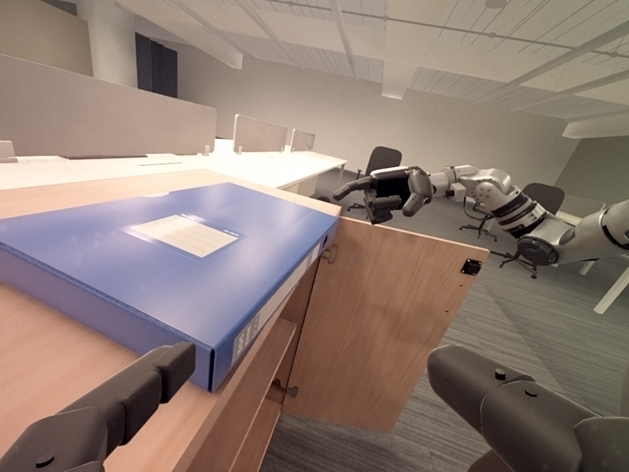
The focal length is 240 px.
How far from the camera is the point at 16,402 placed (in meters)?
0.125

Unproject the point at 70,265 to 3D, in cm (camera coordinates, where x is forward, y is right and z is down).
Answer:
(16.6, -16.7, 2.0)

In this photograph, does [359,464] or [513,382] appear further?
[359,464]

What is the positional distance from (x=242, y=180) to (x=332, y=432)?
3.322 ft

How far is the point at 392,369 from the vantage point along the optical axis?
0.837m

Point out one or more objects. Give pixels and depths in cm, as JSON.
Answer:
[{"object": "blue folder", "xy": [155, 254], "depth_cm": 19.9}, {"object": "cabinet door", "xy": [349, 334], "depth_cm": 78.7}]

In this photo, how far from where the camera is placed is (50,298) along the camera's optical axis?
173 mm

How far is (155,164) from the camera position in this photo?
3.836 ft

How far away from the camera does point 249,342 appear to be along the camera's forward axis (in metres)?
0.180

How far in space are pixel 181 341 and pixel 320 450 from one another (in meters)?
1.057

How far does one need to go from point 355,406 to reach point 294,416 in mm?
259

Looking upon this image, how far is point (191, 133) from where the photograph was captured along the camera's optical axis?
1.501 metres

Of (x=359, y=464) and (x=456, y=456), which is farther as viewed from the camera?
(x=456, y=456)

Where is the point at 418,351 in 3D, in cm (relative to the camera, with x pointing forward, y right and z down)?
(80.2, 34.4, 38.1)

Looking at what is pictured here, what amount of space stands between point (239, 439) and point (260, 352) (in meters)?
0.205

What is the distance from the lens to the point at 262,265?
222 millimetres

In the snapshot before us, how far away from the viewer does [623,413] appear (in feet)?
0.884

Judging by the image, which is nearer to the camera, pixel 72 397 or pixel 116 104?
pixel 72 397
